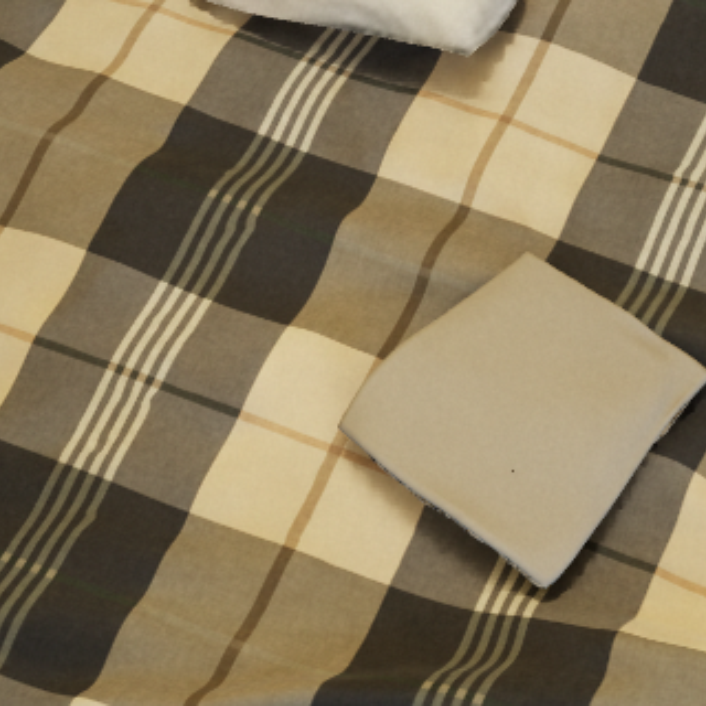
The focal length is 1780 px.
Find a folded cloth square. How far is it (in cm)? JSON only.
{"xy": [501, 446], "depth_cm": 117.8}
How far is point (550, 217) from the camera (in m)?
1.308
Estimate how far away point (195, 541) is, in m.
1.182
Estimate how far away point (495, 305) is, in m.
1.235
